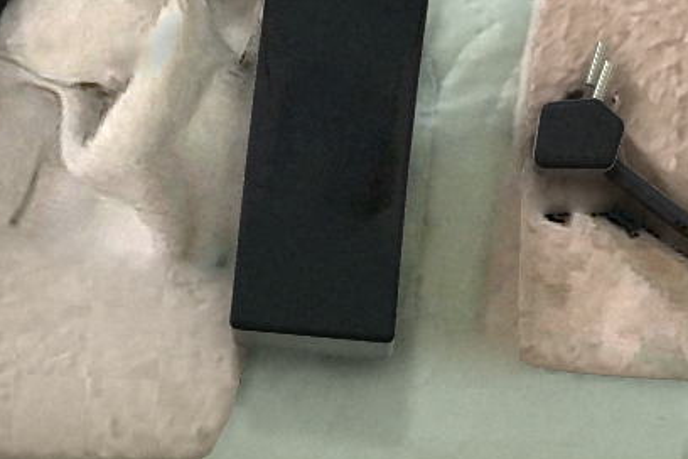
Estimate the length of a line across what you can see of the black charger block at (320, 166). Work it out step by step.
True span ≈ 5.3 cm
Opposite edges: (246, 159), (407, 175)
Span in pixels = sqrt((407 - 246)^2 + (175 - 159)^2) = 162 px
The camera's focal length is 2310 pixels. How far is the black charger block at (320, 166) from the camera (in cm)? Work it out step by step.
Depth = focal length * true span / span in pixels = 2310 * 5.3 / 162 = 75.6 cm
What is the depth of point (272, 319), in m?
0.745
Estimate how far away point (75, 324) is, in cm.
77.4
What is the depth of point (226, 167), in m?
0.789
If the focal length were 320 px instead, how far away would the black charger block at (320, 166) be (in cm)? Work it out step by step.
Depth = focal length * true span / span in pixels = 320 * 5.3 / 162 = 10.5 cm
